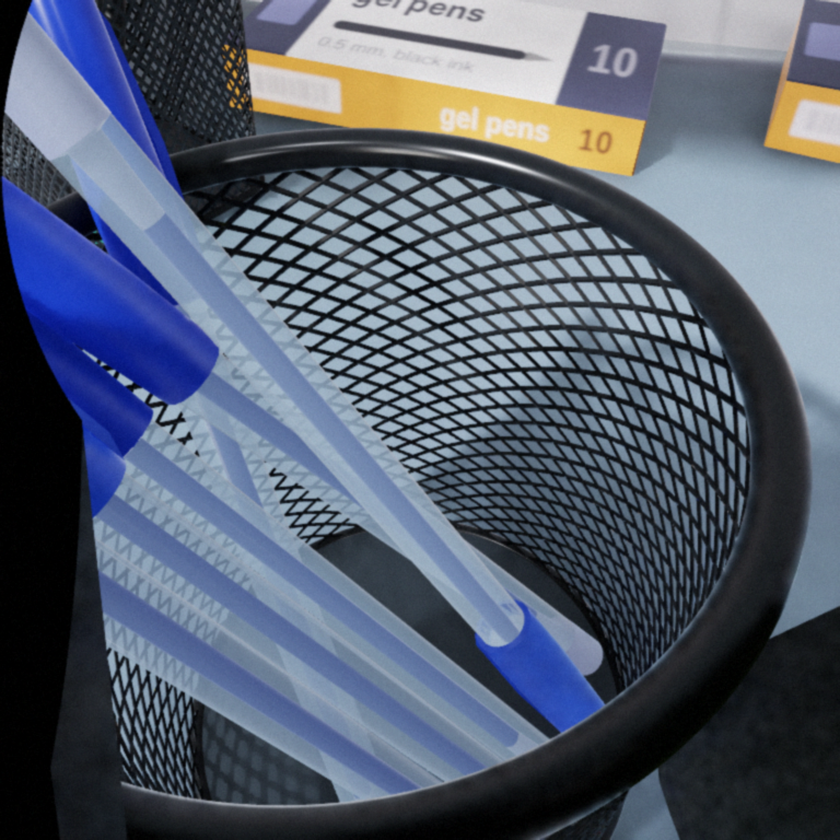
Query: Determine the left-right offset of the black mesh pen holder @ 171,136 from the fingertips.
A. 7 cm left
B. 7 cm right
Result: A
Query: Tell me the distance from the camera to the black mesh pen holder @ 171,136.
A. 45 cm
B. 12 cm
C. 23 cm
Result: C
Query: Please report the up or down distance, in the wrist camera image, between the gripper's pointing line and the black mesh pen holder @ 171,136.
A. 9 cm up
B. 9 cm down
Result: A
